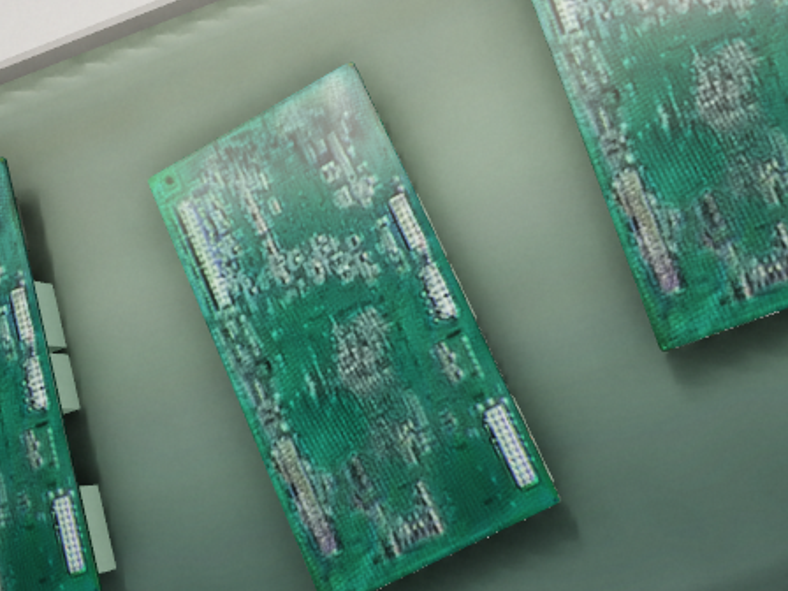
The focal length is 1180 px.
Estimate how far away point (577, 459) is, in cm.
38.7
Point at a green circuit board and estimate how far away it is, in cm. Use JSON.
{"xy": [335, 342], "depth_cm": 39.5}
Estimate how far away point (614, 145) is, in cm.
37.7
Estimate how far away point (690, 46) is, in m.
0.37
